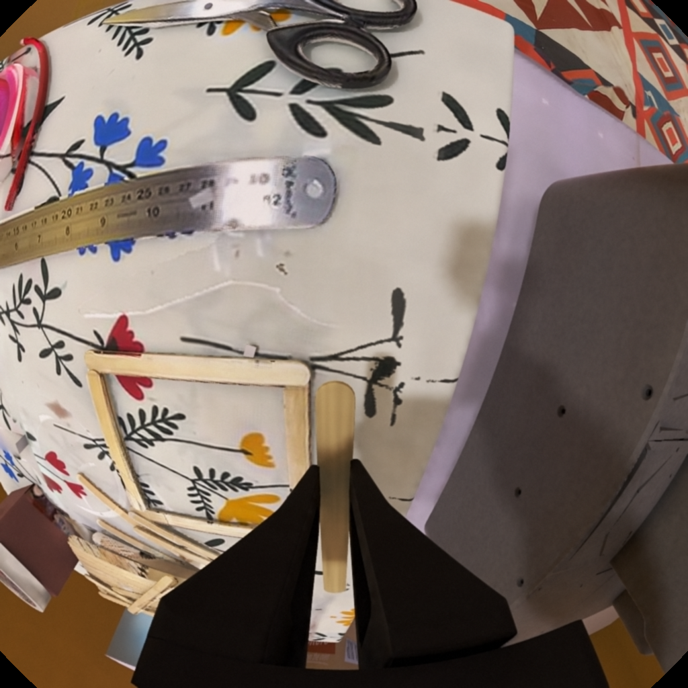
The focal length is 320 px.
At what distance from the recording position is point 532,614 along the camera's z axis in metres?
0.183

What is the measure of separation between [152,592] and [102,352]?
19.0cm

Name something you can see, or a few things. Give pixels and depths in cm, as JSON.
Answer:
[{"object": "steel ruler", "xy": [138, 201], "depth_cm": 10.5}, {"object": "black handled scissors", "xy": [295, 39], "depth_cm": 8.2}, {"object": "wooden popsicle stick", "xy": [332, 517], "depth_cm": 11.3}]

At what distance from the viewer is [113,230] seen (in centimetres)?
10.9

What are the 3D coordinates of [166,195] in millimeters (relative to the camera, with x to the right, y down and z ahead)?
(-72, -60, 106)

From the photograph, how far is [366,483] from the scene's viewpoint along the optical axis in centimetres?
8.2

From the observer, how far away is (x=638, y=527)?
0.494ft

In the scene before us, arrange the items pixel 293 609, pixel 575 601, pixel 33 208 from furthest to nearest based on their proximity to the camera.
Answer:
pixel 575 601 → pixel 33 208 → pixel 293 609

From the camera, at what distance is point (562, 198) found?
215 mm

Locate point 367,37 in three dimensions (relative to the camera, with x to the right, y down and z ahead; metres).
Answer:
(0.009, -0.118, 0.081)

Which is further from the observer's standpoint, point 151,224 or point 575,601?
point 575,601

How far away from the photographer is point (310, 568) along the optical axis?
0.080m

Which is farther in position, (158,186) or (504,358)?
(504,358)

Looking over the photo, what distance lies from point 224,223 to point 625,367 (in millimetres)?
230

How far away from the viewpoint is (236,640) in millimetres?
29

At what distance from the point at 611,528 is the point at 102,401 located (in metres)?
0.334

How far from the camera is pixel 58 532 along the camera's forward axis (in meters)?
0.161

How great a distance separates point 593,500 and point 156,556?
1.037ft
